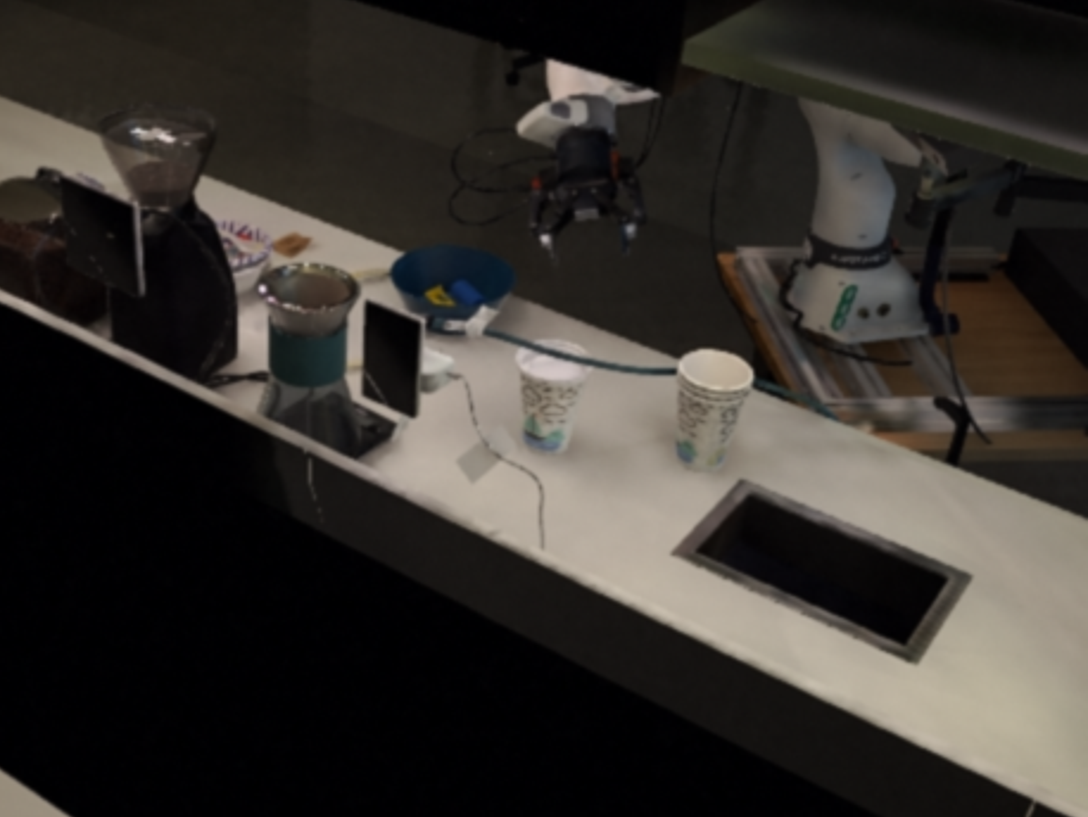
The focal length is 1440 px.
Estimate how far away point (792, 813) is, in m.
1.417
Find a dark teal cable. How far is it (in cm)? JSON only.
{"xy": [478, 328], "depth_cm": 153.4}
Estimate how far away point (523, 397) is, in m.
1.749
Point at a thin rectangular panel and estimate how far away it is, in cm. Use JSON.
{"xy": [96, 257], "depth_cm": 164.1}
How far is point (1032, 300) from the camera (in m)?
2.413
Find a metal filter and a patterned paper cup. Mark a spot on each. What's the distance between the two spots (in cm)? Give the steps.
Metal filter: pixel (319, 288), depth ≈ 164.1 cm
Patterned paper cup: pixel (545, 421), depth ≈ 174.5 cm
Offset in the image plane ≈ 30.3 cm
Depth offset = 174.5 − 164.1 = 10.4 cm
Total distance = √(offset in the image plane² + depth offset²) = √(30.3² + 10.4²) = 32.0 cm
